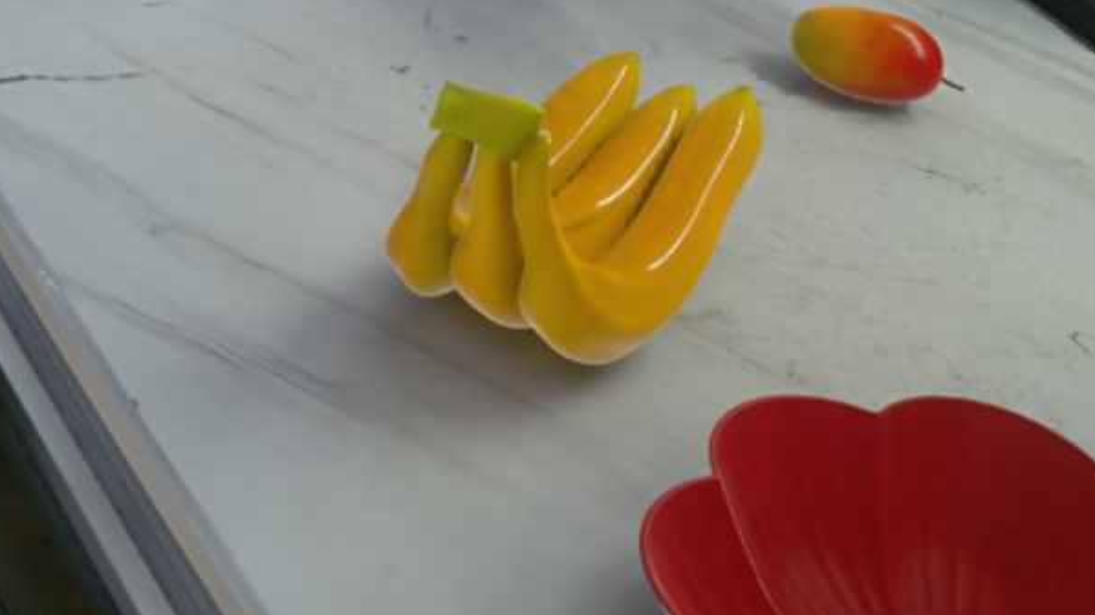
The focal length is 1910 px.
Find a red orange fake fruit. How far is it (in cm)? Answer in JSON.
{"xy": [914, 59], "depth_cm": 99.2}
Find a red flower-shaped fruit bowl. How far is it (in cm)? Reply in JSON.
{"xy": [949, 557], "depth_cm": 68.2}
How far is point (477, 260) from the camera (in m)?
0.69
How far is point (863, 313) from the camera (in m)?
0.83
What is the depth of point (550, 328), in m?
0.69
